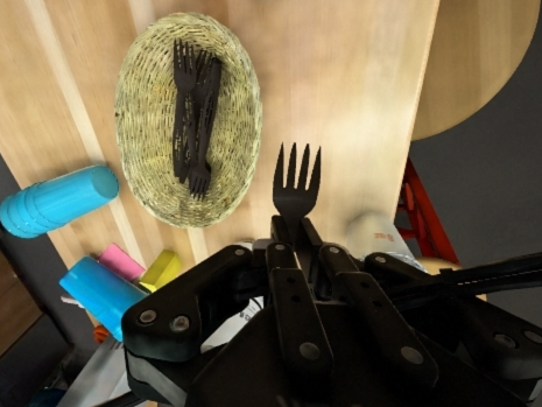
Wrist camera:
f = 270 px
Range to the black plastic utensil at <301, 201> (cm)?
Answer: 16.2cm
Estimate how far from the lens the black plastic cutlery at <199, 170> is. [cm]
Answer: 33.5cm
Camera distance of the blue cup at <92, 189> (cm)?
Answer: 33.8cm
